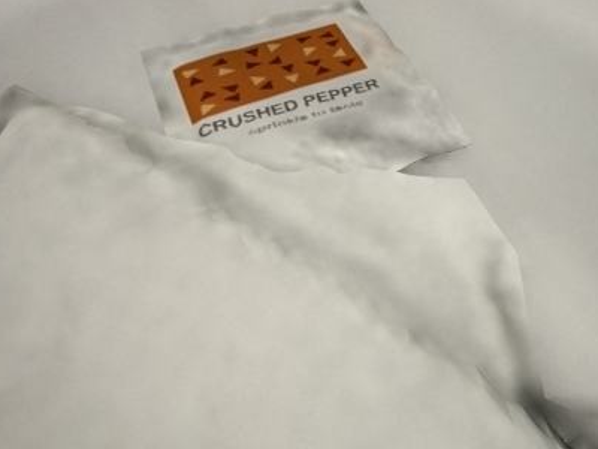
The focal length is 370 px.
What's the camera depth reading for the paper packet @ x=335, y=65 in cm? Round it. Say it as you would aloud.
Nine centimetres.
What's the camera depth reading for the spot at pixel x=48, y=184 in cm? Round it. Say it as you would aloud.
Six centimetres.
What's the camera depth reading for the spot at pixel x=565, y=21 in cm? Round it. Say it as you would aloud.
Ten centimetres.
What's the camera depth reading for the spot at pixel x=522, y=306 in cm? Round it. Say it as you would aloud.
Six centimetres.
What's the camera depth reading for the spot at pixel x=208, y=183 in cm? Round it. Say it as you would aloud.
Seven centimetres.
What's the camera depth reading for the spot at pixel x=425, y=265 in cm? Round it. Say it as you would aloud.
Six centimetres.
What's the depth of the spot at pixel x=214, y=23 in this frame in cm? Round it. Say it as you would aloud.
Ten centimetres.
